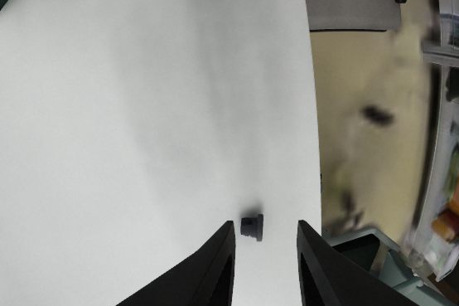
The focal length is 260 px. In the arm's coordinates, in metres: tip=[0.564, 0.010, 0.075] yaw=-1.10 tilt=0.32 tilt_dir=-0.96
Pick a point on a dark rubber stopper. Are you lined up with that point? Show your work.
Dark rubber stopper: pixel (253, 230)
Going straight down, the gripper lands at: (240, 180)
Gap right in the image: about 0.003 m
Gap up in the image: about -0.030 m
Image right, in the arm's axes = (cos(yaw), sin(yaw)) = (cos(-1.10), sin(-1.10)) = (0.454, -0.891)
Image up, in the arm's axes = (-sin(yaw), cos(yaw)) = (0.891, 0.454)
Move = gap right * image right + gap up * image up = 0.003 * (0.454, -0.891) + (-0.030) * (0.891, 0.454) = (-0.025, -0.016) m
New position = tip + move = (0.564, 0.010) + (-0.025, -0.016) = (0.539, -0.006) m
Distance to move = sqrt((-0.025)^2 + (-0.016)^2) = 0.030 m
Lined up (within 0.02 m)? 0.030 >= 0.02, so no
